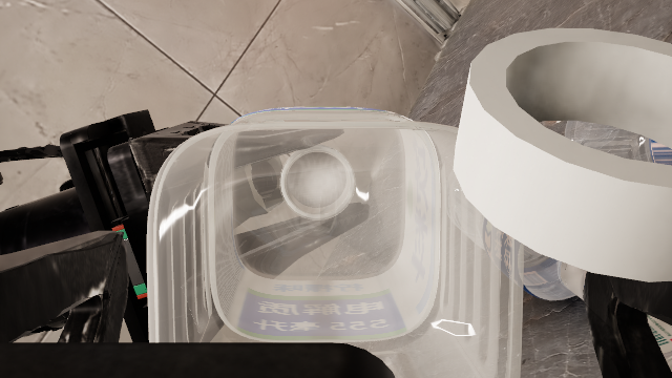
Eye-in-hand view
How far ahead of your fingertips is the spot at pixel 542,361, counting only the way the gripper faces, in centimetres? Round it.

23 cm.

how much do i slide the jaws over and up or down so they're lined up on the spot at pixel 531,326
(in centimetres) Round it.

12 cm right and 20 cm down.

Does the spot at pixel 1,159 lie left or right of the jaws?

Left.

Up or down, in the image from the gripper's camera, to point the fingers at the spot at pixel 542,361?

Down.

Work out how far left or right the spot at pixel 542,361 is from the claw. (in centimetres) Round it.

11 cm right.

Please tell me the depth of the spot at pixel 531,326 as seen from the camera. (in centimetres) Round it.

48 cm.

What is the projected distance from the fingertips to the spot at pixel 1,159 along the approach direction, in centimetres? Round it.

30 cm.

